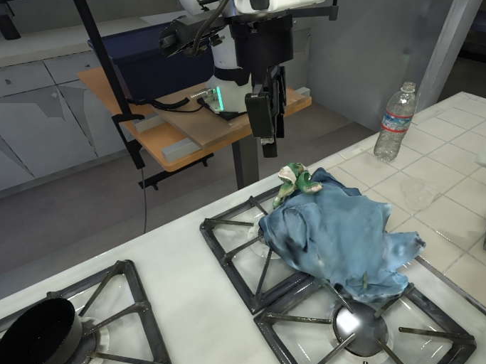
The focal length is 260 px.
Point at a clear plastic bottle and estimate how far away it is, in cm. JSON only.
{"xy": [385, 146], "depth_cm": 66.3}
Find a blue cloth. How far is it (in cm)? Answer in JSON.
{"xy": [314, 232], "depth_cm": 45.3}
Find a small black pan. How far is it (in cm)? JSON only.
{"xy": [50, 333], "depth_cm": 39.3}
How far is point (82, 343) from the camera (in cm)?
40.9
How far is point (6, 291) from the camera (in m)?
1.48
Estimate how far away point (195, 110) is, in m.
0.95
